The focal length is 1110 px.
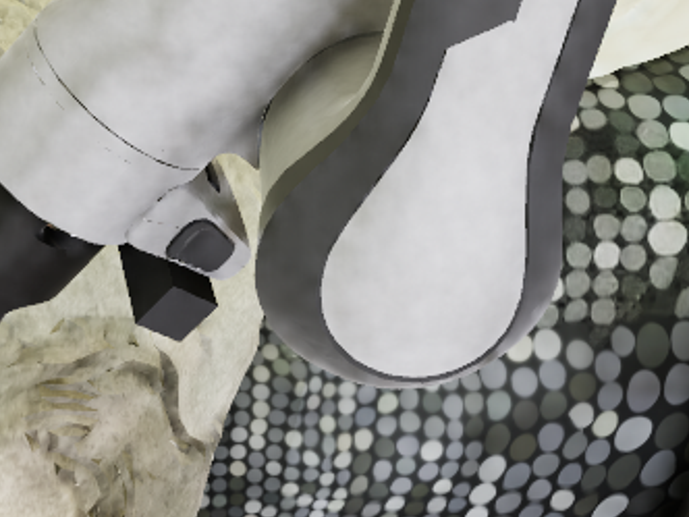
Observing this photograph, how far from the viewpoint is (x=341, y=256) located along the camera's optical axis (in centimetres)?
33.8

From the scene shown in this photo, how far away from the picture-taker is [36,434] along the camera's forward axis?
2.258ft

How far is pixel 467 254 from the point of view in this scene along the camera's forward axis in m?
0.338

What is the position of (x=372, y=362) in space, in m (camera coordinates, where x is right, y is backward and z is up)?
(0.009, -0.355, -0.032)

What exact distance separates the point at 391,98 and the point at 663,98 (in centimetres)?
65.9

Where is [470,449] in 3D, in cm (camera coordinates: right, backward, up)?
(9.2, -83.1, -13.9)

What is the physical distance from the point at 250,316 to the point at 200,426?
7.9 cm

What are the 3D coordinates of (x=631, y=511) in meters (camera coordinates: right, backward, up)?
(0.234, -0.931, -0.205)

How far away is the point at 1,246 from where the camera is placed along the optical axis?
424 mm

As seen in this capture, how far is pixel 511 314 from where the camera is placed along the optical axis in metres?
0.355

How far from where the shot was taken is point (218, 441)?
75.3 cm

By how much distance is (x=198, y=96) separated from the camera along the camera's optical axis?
0.396m

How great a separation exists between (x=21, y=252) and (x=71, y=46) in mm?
86

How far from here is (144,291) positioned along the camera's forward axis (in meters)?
0.466

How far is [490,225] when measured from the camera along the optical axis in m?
0.338
